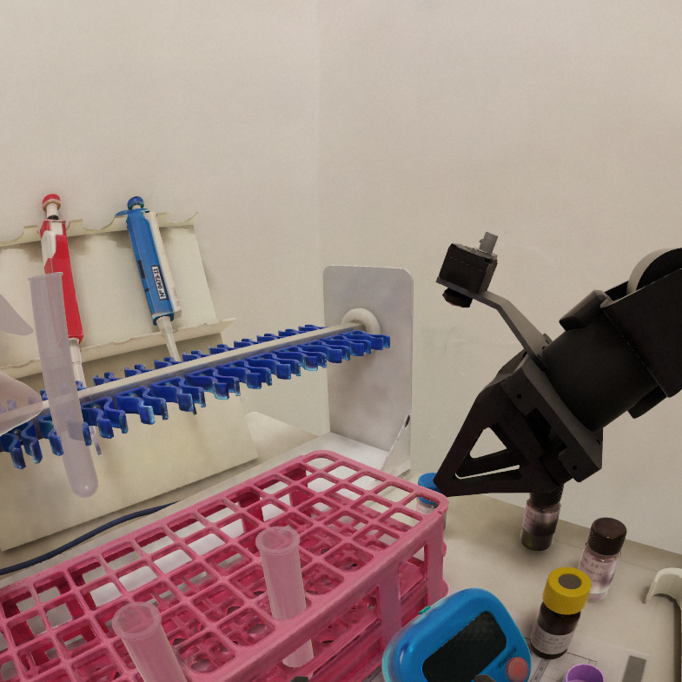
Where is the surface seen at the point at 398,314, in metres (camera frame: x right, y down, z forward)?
(0.047, -0.022, 0.370)

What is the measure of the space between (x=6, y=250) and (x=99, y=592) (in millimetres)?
292

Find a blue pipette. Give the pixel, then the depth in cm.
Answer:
(155, 292), 36.7 cm

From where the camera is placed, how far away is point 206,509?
234mm

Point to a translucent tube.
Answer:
(283, 606)

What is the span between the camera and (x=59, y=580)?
0.173 meters

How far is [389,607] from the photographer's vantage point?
0.627ft

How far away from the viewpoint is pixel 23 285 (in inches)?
12.93

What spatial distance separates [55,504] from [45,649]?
0.160 meters

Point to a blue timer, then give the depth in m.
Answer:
(440, 662), 0.154 m

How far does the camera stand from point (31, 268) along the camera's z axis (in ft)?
1.102

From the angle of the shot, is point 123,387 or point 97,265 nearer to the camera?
point 123,387

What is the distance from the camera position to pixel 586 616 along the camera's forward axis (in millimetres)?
204

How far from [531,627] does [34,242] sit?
1.569 ft

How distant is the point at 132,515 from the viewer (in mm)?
322

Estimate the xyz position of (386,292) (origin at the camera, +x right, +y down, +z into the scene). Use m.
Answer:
(0.037, -0.040, 0.375)

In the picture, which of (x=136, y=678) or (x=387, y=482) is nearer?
(x=136, y=678)

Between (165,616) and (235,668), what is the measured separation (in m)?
0.042

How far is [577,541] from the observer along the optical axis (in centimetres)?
27.4

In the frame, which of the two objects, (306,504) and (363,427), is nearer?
(306,504)
